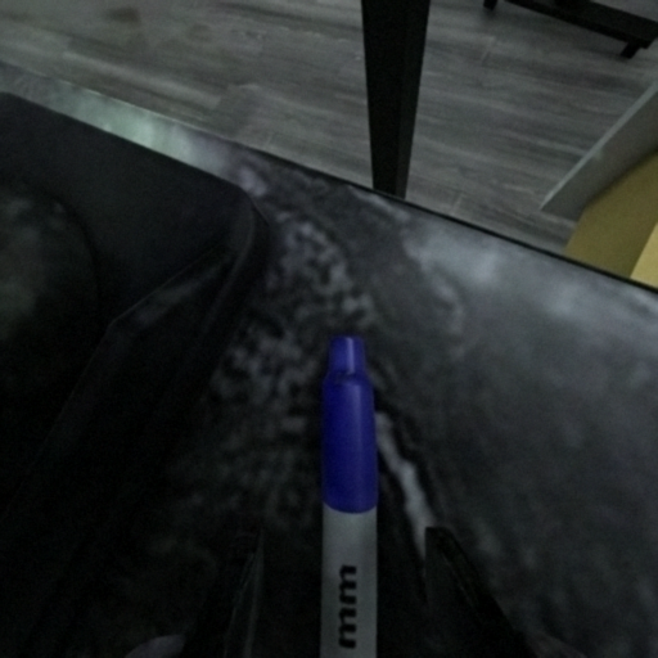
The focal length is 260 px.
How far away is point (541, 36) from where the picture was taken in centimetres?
100.8

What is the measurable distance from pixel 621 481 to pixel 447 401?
59 millimetres

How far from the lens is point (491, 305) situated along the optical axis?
0.346ft

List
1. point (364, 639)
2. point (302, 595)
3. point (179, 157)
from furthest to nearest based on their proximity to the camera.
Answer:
point (179, 157) → point (302, 595) → point (364, 639)

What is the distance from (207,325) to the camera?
110 millimetres

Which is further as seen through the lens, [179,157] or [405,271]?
[179,157]

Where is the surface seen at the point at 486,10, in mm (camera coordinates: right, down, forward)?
(636, -1284, 1068)

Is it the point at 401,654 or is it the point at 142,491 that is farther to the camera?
the point at 142,491

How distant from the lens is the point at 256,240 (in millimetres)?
114

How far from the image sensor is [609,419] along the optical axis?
0.09 metres

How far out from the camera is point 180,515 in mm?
120

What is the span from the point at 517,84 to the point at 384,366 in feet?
4.82

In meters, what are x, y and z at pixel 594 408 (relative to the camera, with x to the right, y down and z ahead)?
(0.094, 0.028, 0.094)

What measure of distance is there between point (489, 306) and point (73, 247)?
0.591ft

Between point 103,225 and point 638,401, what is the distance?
23.2cm

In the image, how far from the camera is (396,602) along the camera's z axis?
9.8 cm

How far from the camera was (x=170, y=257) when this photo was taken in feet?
0.39
